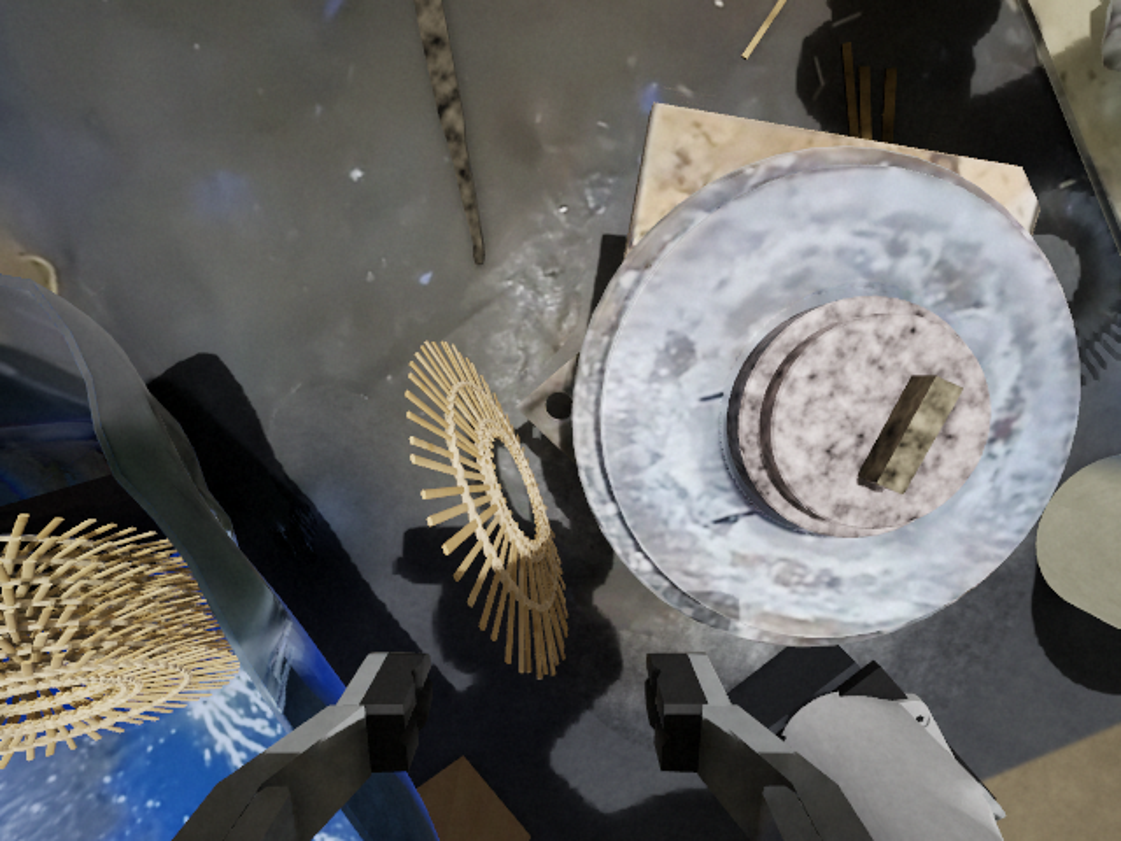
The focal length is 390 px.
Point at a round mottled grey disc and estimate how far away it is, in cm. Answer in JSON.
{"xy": [834, 375], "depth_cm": 14.8}
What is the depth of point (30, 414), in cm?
33.6
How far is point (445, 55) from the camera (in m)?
0.393
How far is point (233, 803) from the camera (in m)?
0.065
